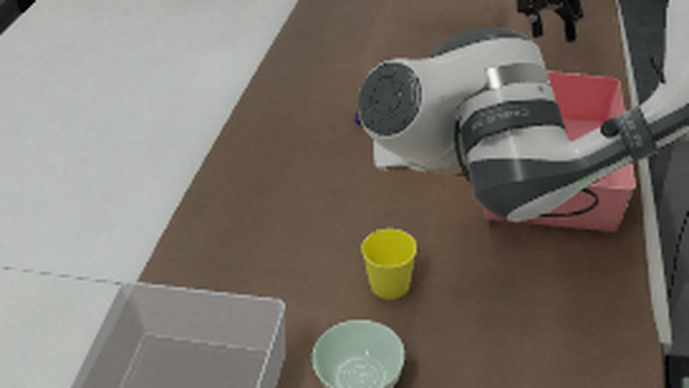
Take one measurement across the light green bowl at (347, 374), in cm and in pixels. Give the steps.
Actual size ≈ 12.0 cm
Edge pixels: (312, 361), (403, 361)
Size in pixels = 403 - 312 = 91 px
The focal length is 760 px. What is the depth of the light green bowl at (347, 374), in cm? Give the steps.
Depth = focal length · actual size / size in pixels = 760 · 12.0 / 91 = 100.2 cm
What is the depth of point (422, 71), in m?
0.670
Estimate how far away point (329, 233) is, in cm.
122.0
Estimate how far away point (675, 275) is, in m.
1.869
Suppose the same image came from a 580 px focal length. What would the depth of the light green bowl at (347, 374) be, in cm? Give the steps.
Depth = focal length · actual size / size in pixels = 580 · 12.0 / 91 = 76.5 cm
